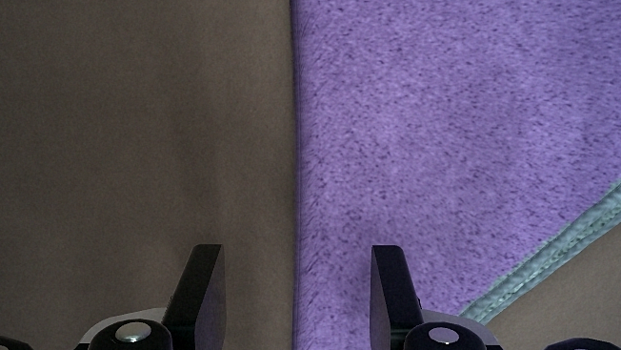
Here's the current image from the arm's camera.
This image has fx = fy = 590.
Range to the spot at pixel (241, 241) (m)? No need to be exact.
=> roughly 0.15 m
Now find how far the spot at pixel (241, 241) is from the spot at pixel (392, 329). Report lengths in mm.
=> roughly 60 mm
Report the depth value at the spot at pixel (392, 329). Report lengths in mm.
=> roughly 95 mm
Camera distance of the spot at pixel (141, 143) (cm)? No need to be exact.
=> roughly 14 cm
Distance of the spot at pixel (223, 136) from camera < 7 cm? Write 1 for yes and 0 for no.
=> 0
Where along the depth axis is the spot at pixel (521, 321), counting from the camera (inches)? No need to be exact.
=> roughly 6 in
